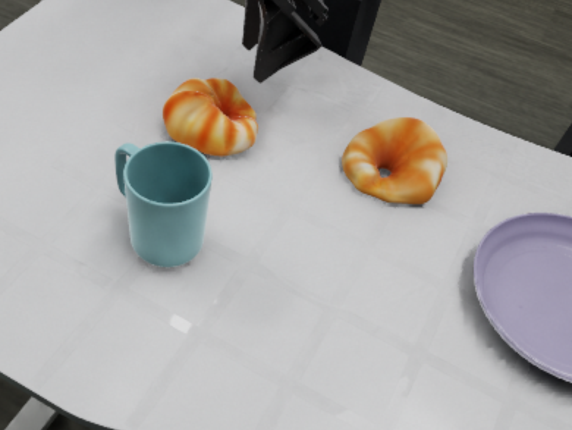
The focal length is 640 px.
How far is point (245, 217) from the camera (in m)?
0.659
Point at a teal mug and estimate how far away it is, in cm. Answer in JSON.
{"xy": [147, 179], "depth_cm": 60.1}
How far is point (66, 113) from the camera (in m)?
0.728
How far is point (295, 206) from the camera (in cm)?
67.4
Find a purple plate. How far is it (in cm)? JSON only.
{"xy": [533, 297], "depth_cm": 62.6}
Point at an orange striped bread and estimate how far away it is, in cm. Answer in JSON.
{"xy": [197, 113], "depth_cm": 68.6}
